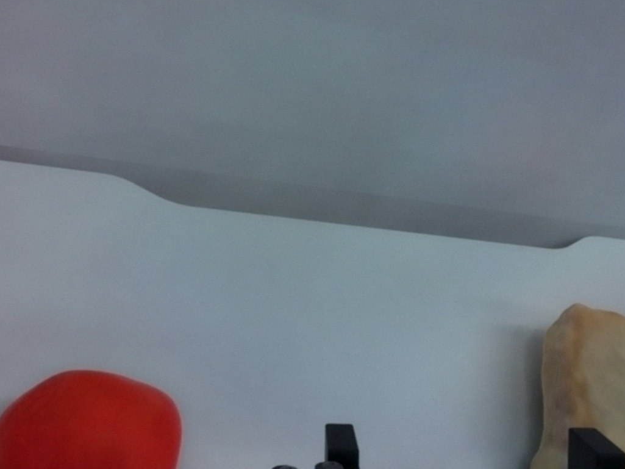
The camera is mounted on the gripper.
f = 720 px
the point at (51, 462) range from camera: 281mm
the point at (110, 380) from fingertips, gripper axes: 121mm left; 15mm down; 115mm forward
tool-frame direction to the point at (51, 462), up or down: down
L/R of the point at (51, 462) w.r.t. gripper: left
